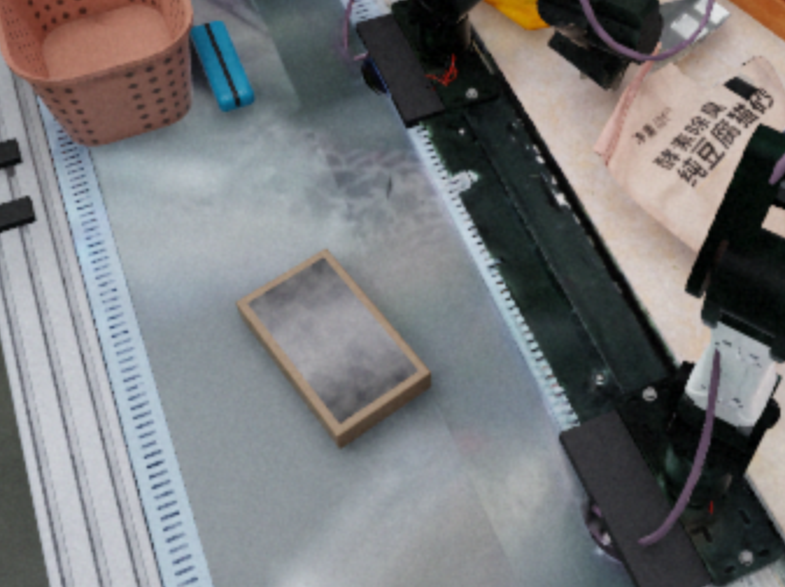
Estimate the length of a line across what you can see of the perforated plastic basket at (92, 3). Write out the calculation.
True span ≈ 20.5 cm
Edge pixels: (0, 49), (190, 2)
Apparent span = √((190 - 0)² + (49 - 2)²) = 196 px
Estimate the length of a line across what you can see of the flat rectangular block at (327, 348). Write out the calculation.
True span ≈ 11.3 cm
Edge pixels: (287, 379), (379, 310)
Apparent span = √((379 - 287)² + (379 - 310)²) = 115 px
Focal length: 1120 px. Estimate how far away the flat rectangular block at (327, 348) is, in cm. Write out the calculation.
Depth = focal length · true span / apparent span = 1120 · 11.3 / 115 = 110.1 cm
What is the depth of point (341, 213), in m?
1.248
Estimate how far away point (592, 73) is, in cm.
129.2
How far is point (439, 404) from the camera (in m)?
1.107
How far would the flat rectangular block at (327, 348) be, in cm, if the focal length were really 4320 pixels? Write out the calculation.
Depth = focal length · true span / apparent span = 4320 · 11.3 / 115 = 424.5 cm
